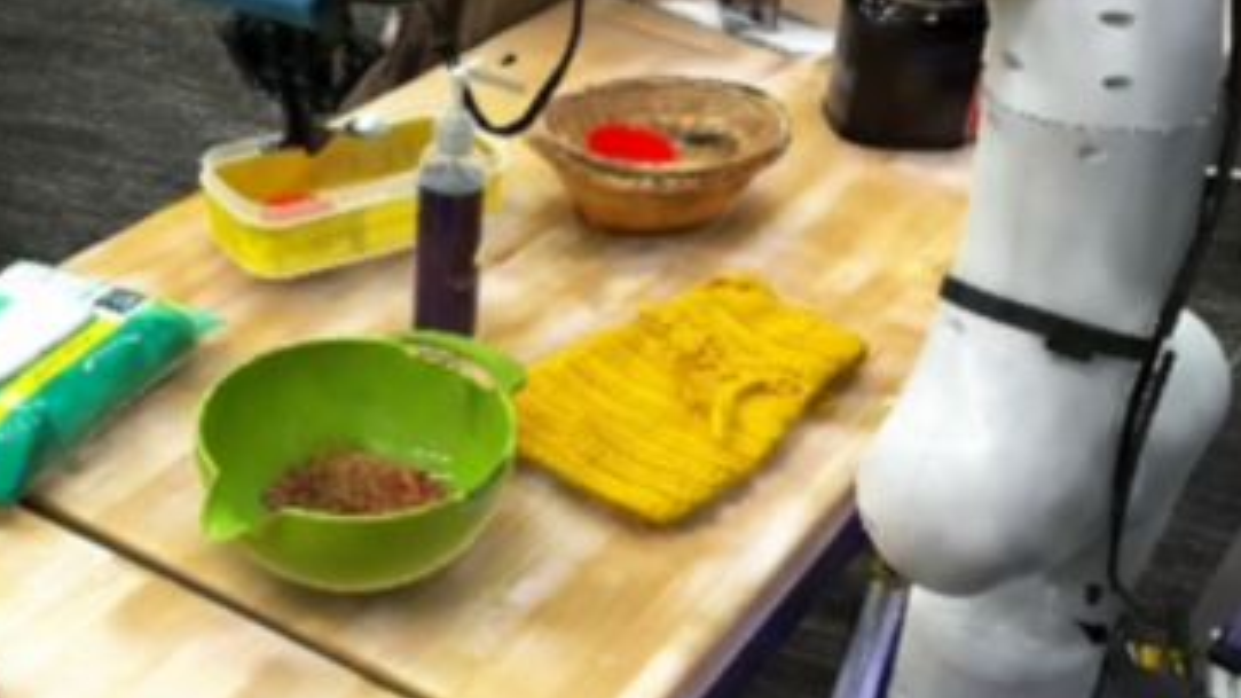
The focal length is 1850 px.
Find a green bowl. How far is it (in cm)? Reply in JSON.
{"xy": [407, 428], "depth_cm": 117.7}
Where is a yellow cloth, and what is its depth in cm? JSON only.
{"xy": [654, 428], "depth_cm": 123.1}
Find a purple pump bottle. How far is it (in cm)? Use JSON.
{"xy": [434, 263], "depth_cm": 128.1}
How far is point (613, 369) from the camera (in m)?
1.283
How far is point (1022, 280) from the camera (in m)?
0.899
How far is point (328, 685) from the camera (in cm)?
102.1
